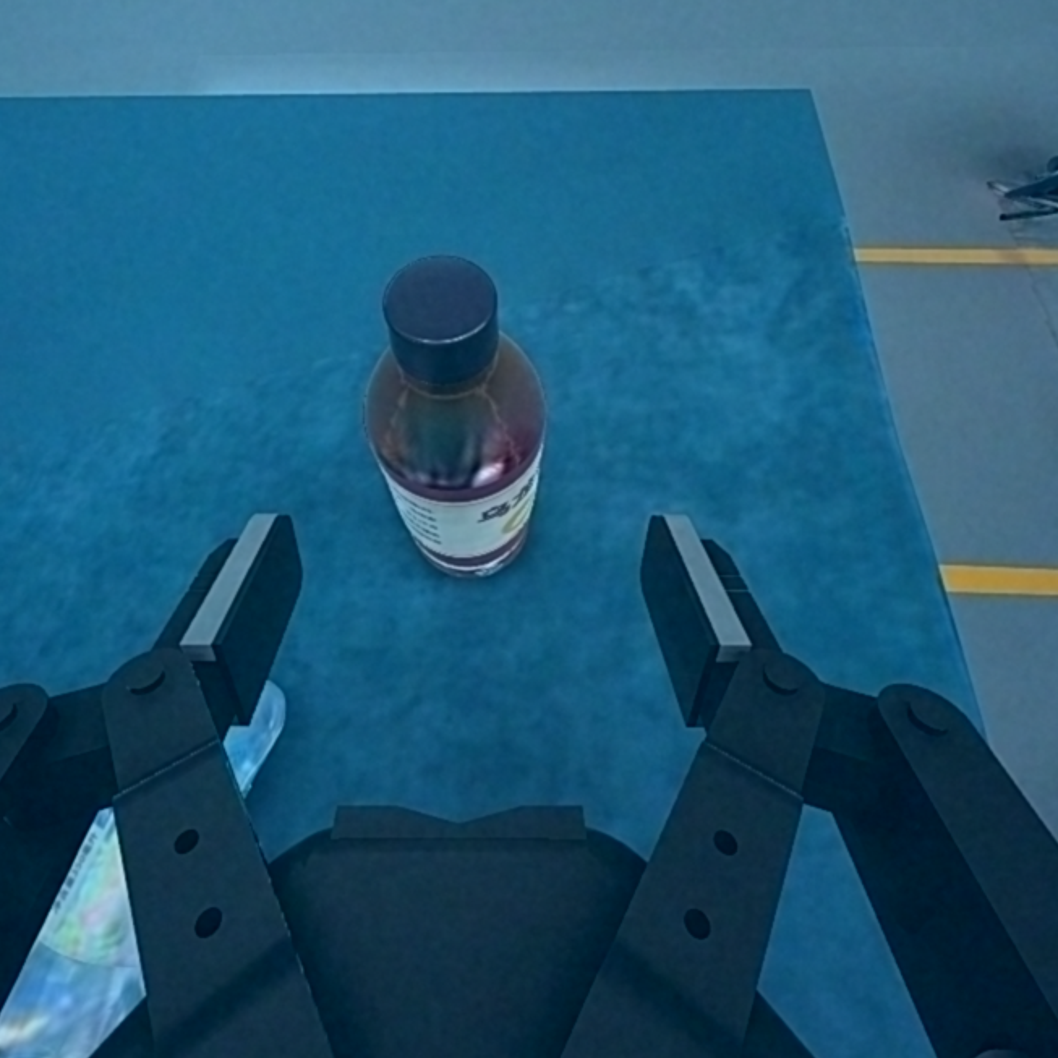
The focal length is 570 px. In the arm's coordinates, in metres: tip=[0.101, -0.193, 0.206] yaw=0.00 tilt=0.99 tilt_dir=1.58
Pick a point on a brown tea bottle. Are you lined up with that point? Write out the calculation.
Brown tea bottle: at (472, 501)
Going straight down, the gripper lands at: (482, 637)
Error right in the image ≈ -0.002 m
Error up in the image ≈ 0.029 m
Image right, in the arm's axes = (cos(yaw), sin(yaw)) = (cos(0.00), sin(0.00)) = (1.000, 0.000)
Image up, in the arm's axes = (-sin(yaw), cos(yaw)) = (0.000, 1.000)
Move = error right × image right + error up × image up = -0.002 × (1.000, 0.000) + 0.029 × (0.000, 1.000) = (-0.002, 0.029) m
Goal = tip + move = (0.101, -0.193) + (-0.002, 0.029) = (0.099, -0.164) m
Length of the move = √((-0.002)² + 0.029²) = 0.029 m
Lined up (within 0.02 m)? 0.029 ≥ 0.02, so no
